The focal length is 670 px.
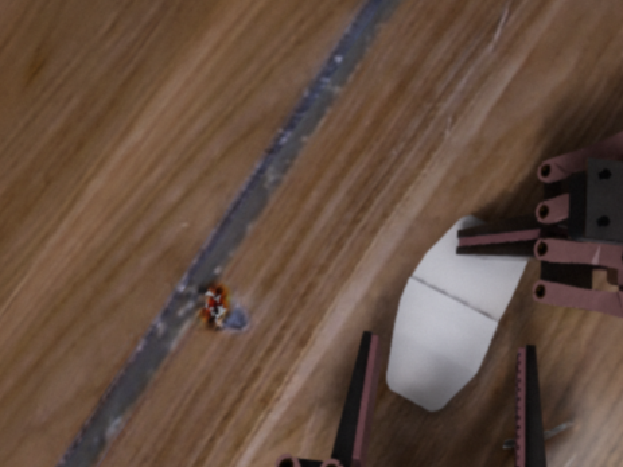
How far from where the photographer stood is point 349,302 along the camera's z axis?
14.47 inches

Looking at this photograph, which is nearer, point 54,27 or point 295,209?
point 295,209

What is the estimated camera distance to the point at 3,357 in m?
0.412

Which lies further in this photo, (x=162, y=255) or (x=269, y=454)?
(x=162, y=255)

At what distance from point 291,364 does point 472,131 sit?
0.537 ft

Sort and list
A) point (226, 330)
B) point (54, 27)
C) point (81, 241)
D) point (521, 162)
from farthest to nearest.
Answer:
point (54, 27) → point (81, 241) → point (226, 330) → point (521, 162)

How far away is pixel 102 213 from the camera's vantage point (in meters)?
0.412

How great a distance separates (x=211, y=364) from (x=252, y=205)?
92 mm

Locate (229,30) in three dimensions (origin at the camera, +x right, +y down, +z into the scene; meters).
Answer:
(-0.050, -0.126, 0.412)

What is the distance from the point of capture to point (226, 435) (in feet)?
1.222

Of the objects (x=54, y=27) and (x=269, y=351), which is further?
(x=54, y=27)

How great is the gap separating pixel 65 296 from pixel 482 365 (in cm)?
24.5

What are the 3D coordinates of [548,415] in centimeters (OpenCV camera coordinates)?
(12.1, 9.2, 33.4)

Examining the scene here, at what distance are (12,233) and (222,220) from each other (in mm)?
135

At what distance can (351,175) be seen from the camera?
379 millimetres

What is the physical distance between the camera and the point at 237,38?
410 mm

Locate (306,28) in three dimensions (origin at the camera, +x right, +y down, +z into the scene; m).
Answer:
(-0.003, -0.124, 0.400)

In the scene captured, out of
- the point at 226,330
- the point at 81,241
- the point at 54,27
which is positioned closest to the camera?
the point at 226,330

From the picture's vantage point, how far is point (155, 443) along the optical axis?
381mm

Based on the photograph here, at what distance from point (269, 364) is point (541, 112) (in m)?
0.205

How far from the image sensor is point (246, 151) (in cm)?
39.6

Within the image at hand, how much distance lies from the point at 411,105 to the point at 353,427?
0.612 feet

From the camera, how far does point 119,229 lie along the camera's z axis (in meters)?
0.408
